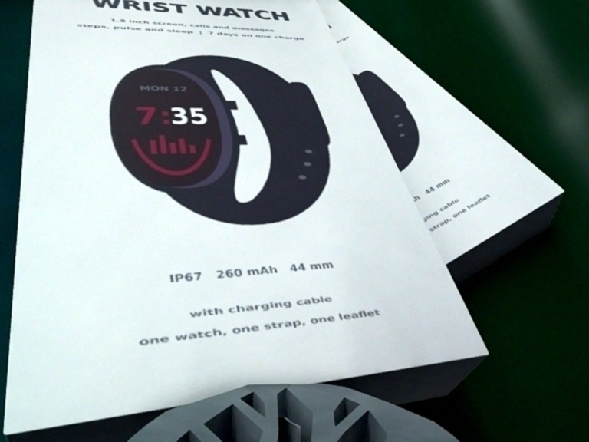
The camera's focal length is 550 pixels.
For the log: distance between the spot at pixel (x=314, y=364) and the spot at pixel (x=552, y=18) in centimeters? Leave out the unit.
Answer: 25.9
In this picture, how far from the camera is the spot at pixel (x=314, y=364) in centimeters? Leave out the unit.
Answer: 11.4
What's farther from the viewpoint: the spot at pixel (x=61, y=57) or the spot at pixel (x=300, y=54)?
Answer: spot at pixel (x=300, y=54)
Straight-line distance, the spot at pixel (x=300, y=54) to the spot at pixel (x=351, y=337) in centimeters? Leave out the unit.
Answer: 10.6
